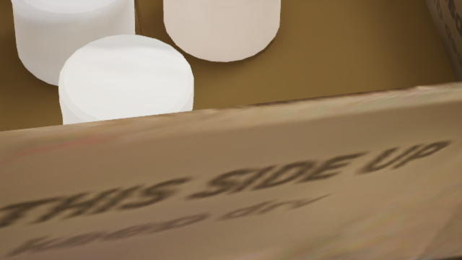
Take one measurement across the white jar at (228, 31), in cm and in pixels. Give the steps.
Physical span: about 6.8 cm
Endpoints: (166, 31), (277, 31)
Span in pixels = 277 - 166 = 111 px
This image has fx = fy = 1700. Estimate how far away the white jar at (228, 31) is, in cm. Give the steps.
Depth = focal length * physical span / span in pixels = 1700 * 6.8 / 111 = 104.1 cm
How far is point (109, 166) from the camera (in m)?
0.844
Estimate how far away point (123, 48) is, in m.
0.942
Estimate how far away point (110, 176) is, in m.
0.849
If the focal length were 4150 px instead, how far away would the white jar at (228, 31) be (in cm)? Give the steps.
Depth = focal length * physical span / span in pixels = 4150 * 6.8 / 111 = 254.2 cm
